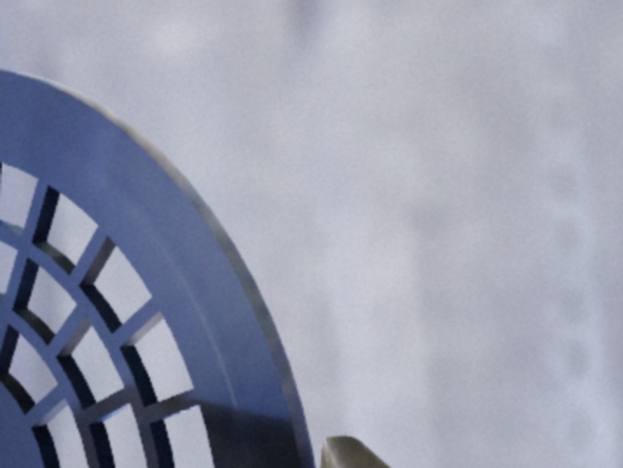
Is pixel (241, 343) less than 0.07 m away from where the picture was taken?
nope
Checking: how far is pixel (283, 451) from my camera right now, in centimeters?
11.9
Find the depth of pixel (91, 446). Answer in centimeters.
13.2
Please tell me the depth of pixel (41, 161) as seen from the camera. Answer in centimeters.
13.4
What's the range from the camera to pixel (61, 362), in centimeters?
13.5
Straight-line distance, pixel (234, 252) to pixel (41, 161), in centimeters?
2.7
